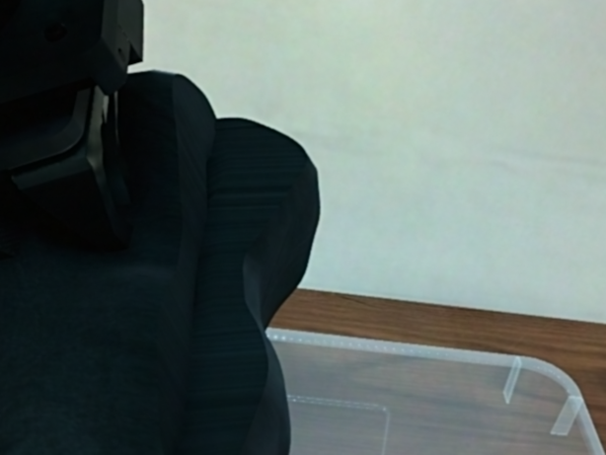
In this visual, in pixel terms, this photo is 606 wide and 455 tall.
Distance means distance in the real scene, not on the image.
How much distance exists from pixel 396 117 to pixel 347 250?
126 millimetres

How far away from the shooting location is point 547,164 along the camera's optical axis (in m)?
0.71

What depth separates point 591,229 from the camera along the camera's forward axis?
2.446 ft

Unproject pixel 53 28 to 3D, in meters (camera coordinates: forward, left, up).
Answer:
(0.208, 0.057, 0.046)

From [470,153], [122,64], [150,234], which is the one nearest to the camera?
[122,64]

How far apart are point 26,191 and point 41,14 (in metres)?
0.04

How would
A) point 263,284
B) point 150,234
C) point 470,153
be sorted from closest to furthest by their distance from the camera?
point 150,234 → point 263,284 → point 470,153

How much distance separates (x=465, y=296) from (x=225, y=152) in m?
0.47

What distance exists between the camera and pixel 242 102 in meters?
0.68

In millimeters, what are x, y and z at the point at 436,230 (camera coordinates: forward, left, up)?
(743, -111, -2)

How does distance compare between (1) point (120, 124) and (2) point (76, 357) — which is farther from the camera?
(1) point (120, 124)

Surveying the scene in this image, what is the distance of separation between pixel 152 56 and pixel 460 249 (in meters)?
0.30

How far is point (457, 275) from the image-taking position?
2.518ft

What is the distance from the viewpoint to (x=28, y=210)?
280 millimetres

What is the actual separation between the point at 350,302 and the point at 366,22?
0.24 m

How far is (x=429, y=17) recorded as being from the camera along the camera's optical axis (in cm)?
64.6

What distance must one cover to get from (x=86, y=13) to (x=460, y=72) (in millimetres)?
494

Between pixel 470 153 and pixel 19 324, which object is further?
pixel 470 153

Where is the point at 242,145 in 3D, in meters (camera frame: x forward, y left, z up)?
(0.351, 0.024, 0.032)

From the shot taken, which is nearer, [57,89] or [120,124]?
[57,89]

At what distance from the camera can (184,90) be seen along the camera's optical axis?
0.33 metres

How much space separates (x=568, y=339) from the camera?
2.524 feet

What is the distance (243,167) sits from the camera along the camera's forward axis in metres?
0.34
